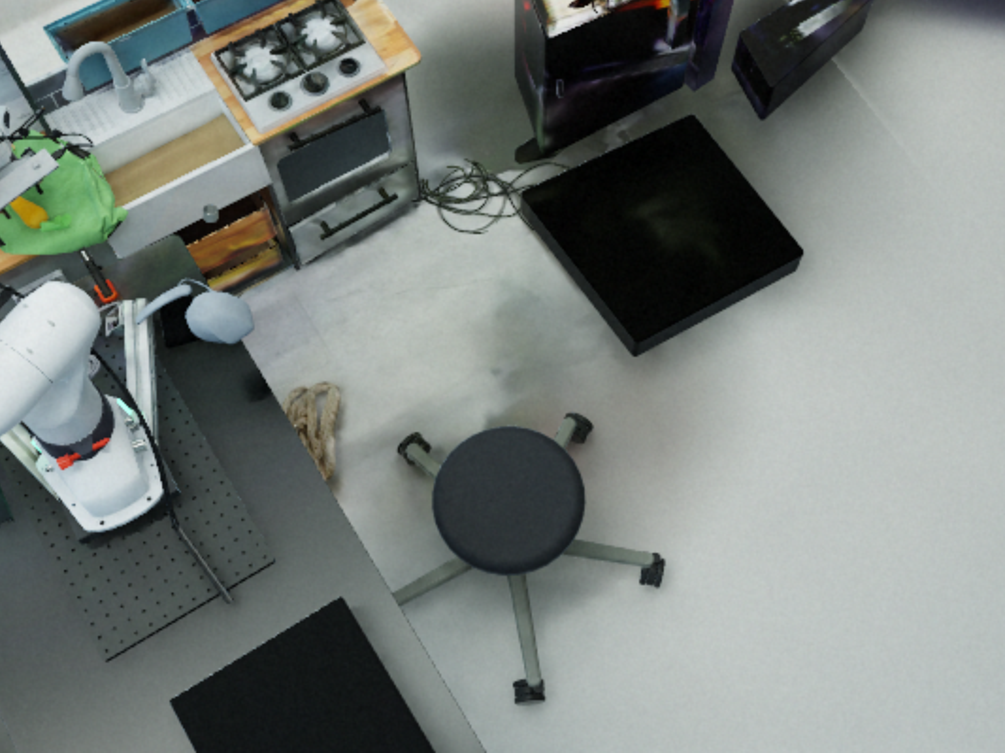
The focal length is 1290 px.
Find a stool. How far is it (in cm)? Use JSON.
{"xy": [527, 482], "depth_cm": 249.8}
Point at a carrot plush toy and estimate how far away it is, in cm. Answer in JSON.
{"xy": [29, 212], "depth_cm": 245.5}
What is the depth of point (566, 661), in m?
2.773
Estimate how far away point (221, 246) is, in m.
2.819
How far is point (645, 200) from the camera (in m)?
3.117
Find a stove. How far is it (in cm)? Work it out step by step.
Pixel: (259, 76)
Opposite edges: (233, 94), (361, 30)
Size in the image = sqrt((361 - 233)**2 + (94 - 30)**2) = 143 px
Real size ~ 29.5 cm
Distance from the camera = focal length * real size / size in the image = 1290 * 29.5 / 143 = 266.1 cm
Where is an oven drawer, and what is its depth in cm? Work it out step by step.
Pixel: (353, 214)
Opposite edges: (294, 245), (416, 181)
Size in the image = sqrt((416 - 294)**2 + (245 - 181)**2) = 138 px
Real size ~ 33.4 cm
Distance from the camera = focal length * real size / size in the image = 1290 * 33.4 / 138 = 312.2 cm
